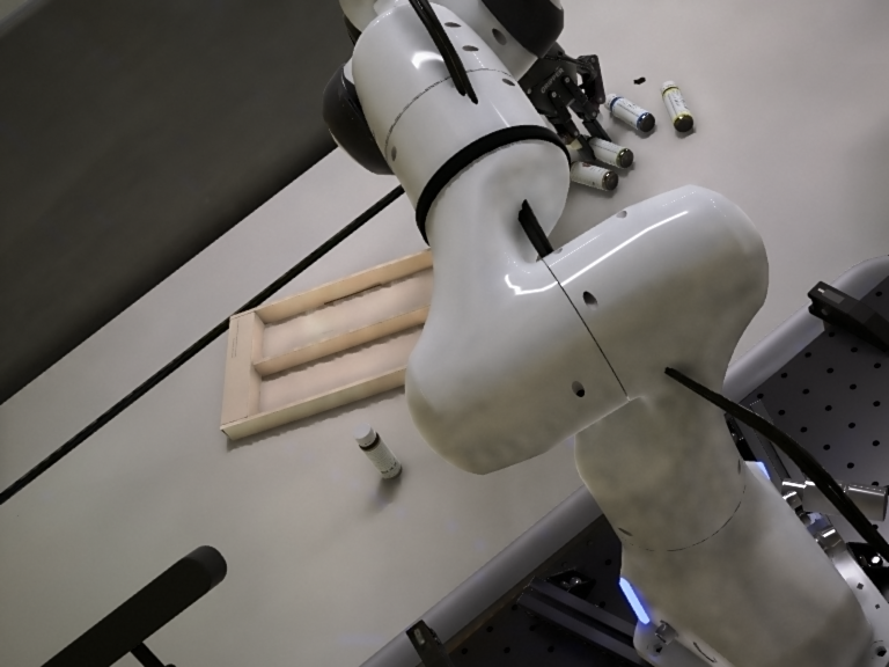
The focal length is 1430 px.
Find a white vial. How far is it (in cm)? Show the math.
Position in the image: (624, 155)
Edges: (590, 146), (633, 161)
Size in the image = sqrt((633 - 590)^2 + (161 - 146)^2) = 46 px
Real size: about 5.6 cm
Distance = focal length * real size / size in the image = 1430 * 5.6 / 46 = 174.1 cm
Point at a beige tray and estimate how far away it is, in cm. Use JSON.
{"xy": [388, 309], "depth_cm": 171.1}
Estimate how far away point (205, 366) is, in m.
1.788
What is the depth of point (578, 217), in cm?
167.8
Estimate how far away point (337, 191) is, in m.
1.905
